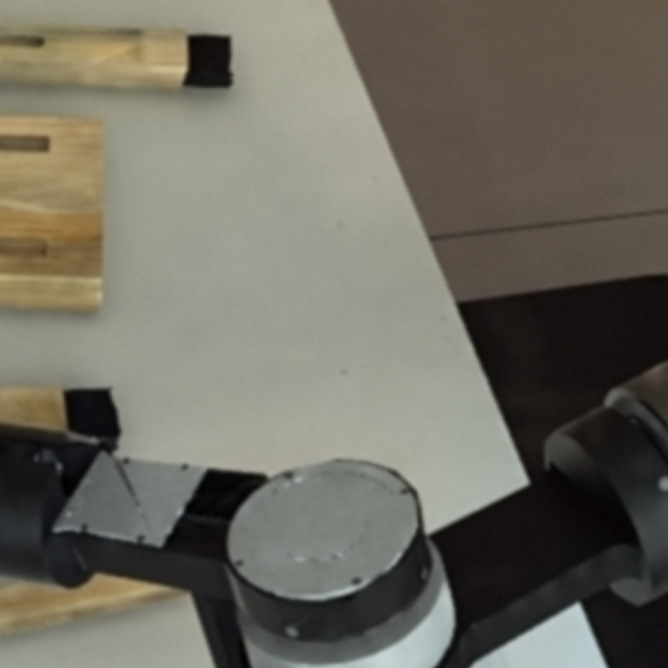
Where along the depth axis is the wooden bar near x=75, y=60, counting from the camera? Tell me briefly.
Measured from the camera, the wooden bar near x=75, y=60 is 1.70 m away.
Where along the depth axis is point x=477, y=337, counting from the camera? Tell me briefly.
Measured from the camera, point x=477, y=337 is 2.18 m away.
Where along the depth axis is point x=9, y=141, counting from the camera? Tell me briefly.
Measured from the camera, point x=9, y=141 is 1.64 m away.
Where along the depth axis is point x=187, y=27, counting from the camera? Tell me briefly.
Measured from the camera, point x=187, y=27 is 1.76 m away.
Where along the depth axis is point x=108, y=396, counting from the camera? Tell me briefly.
Measured from the camera, point x=108, y=396 is 1.52 m away.
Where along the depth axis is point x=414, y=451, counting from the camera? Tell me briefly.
Measured from the camera, point x=414, y=451 is 1.53 m away.
